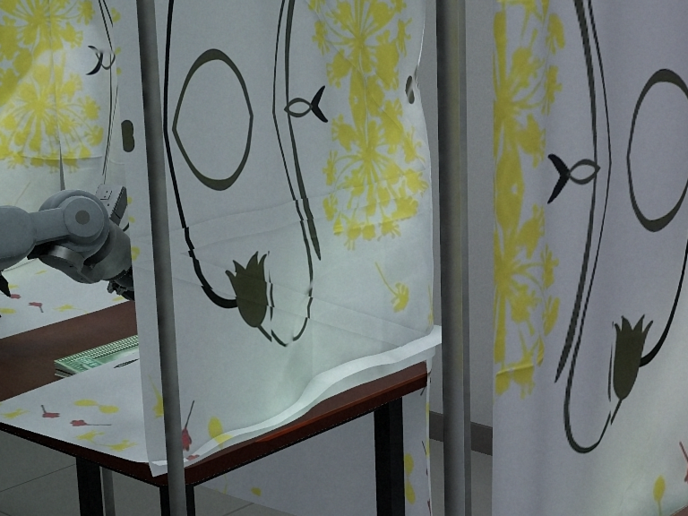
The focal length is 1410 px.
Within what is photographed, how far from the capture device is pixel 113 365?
2.320 m

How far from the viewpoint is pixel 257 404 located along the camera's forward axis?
2014 millimetres

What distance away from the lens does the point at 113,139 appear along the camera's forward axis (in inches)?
112.58

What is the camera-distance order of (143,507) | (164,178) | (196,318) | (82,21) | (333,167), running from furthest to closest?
(143,507) > (82,21) > (333,167) > (196,318) > (164,178)

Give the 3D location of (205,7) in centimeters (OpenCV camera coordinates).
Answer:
(-18.2, -33.0, 186.5)

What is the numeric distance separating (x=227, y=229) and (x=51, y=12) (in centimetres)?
111.5

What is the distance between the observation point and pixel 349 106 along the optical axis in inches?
82.07

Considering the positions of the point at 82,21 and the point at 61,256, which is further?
the point at 82,21

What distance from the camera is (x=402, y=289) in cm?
223.4

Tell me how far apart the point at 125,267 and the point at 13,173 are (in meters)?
1.087

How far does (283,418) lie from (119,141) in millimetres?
995

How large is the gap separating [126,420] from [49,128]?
1.041 m

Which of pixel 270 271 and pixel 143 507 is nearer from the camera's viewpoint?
pixel 270 271

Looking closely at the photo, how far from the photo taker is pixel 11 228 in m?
1.792

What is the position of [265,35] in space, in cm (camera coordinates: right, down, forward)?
(-10.7, -30.5, 194.0)

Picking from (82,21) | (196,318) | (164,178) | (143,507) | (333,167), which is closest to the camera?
(164,178)

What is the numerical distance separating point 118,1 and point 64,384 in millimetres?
735

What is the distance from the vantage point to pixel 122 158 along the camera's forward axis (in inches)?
111.41

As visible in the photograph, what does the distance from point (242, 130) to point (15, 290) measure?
1037 millimetres

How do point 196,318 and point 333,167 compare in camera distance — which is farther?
point 333,167

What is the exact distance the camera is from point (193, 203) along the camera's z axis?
1.886 meters

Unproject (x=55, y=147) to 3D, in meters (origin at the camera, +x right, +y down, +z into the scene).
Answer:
(-0.600, -0.230, 2.950)

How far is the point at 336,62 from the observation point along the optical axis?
2064 millimetres
